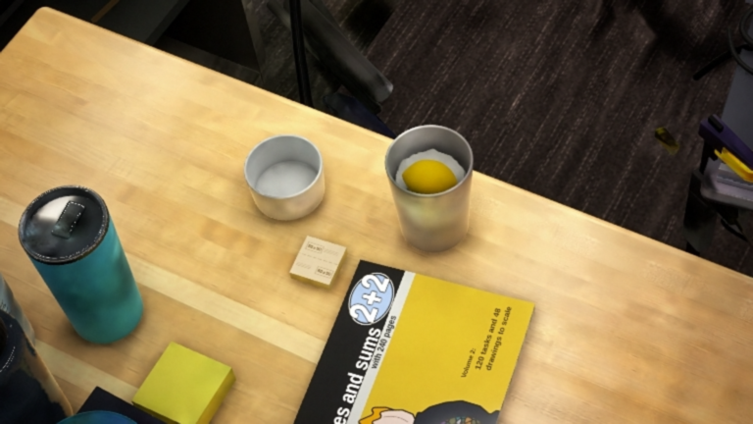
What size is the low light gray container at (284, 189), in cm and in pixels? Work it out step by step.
Physical span: about 9.4 cm
Edges: (284, 134), (284, 219)
Span in the image = 219 - 134 = 85 px
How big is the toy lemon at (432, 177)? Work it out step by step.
Physical span: about 5.4 cm
Edges: (401, 177), (455, 177)
Span in the image = 455 - 401 = 54 px
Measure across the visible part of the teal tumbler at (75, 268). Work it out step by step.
Physical span: about 8.1 cm
Edges: (46, 283), (121, 246)
Span in the image = sqrt((121 - 46)^2 + (283 - 246)^2) = 84 px
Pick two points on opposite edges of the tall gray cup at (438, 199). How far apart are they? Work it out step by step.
Physical span: about 13.9 cm
Edges: (420, 125), (450, 248)
Span in the image = sqrt((450 - 420)^2 + (248 - 125)^2) = 127 px
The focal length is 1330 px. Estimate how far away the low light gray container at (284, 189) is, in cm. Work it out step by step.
Depth = focal length * physical span / span in the image = 1330 * 9.4 / 85 = 147.1 cm
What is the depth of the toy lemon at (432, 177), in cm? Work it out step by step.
Depth = focal length * physical span / span in the image = 1330 * 5.4 / 54 = 133.0 cm
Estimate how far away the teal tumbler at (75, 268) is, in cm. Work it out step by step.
Depth = focal length * physical span / span in the image = 1330 * 8.1 / 84 = 128.2 cm
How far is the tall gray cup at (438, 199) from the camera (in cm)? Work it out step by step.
Depth = focal length * physical span / span in the image = 1330 * 13.9 / 127 = 145.6 cm
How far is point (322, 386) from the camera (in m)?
1.34
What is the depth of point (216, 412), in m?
1.34
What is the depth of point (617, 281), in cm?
138.9
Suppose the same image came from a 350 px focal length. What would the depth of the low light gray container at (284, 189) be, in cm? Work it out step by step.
Depth = focal length * physical span / span in the image = 350 * 9.4 / 85 = 38.7 cm
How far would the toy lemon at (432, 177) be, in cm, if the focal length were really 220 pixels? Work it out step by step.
Depth = focal length * physical span / span in the image = 220 * 5.4 / 54 = 22.0 cm
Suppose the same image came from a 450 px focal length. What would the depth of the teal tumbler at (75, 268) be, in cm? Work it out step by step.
Depth = focal length * physical span / span in the image = 450 * 8.1 / 84 = 43.4 cm
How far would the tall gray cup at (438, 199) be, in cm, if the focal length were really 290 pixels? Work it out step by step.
Depth = focal length * physical span / span in the image = 290 * 13.9 / 127 = 31.7 cm
